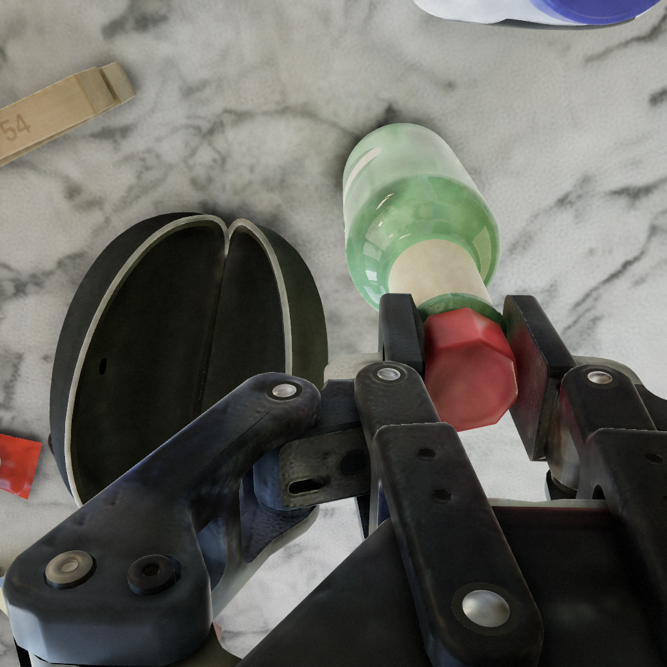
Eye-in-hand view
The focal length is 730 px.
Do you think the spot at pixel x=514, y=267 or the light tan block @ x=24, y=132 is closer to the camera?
the light tan block @ x=24, y=132
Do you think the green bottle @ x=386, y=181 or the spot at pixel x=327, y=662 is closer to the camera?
the spot at pixel x=327, y=662
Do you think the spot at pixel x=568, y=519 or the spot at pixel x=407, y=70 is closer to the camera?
the spot at pixel x=568, y=519
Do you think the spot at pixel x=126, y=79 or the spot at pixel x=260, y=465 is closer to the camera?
the spot at pixel x=260, y=465
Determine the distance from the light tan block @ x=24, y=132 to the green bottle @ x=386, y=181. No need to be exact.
13 centimeters
